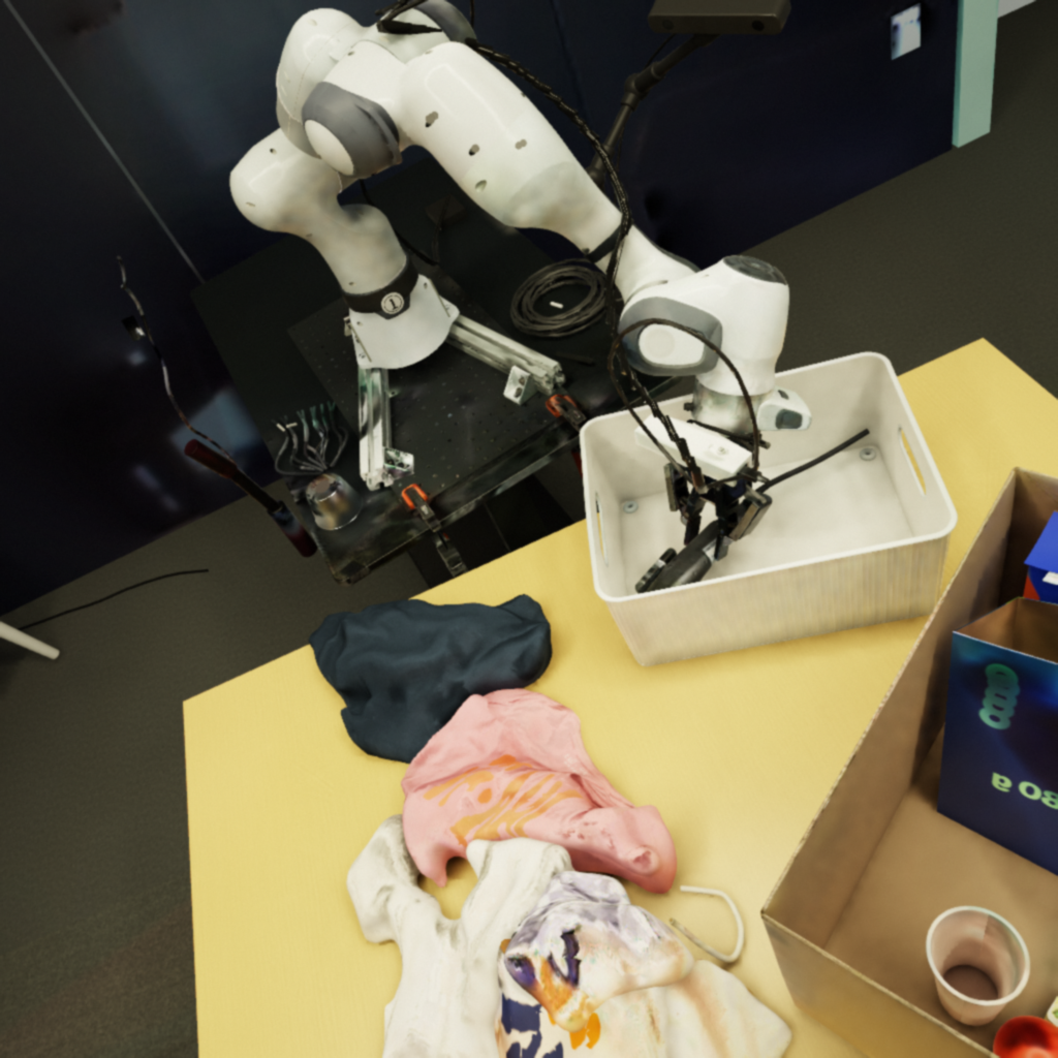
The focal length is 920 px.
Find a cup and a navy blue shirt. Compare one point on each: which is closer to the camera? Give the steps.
Cup: at (974, 959), depth ~ 81.3 cm
Navy blue shirt: at (389, 677), depth ~ 115.1 cm
Comparison: 81.3 < 115.1
Answer: cup
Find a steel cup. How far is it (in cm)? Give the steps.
Position in the image: (323, 498)
Edge pixels: (311, 481), (351, 521)
Span in pixels = sqrt((351 - 311)**2 + (521 - 481)**2) = 57 px
True span ~ 8.5 cm
Depth = focal length * true span / span in pixels = 920 * 8.5 / 57 = 137.2 cm
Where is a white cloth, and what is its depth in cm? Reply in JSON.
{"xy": [431, 1018], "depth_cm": 91.5}
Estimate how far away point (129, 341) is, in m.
2.336
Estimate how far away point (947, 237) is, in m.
2.562
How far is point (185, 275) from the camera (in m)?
2.273
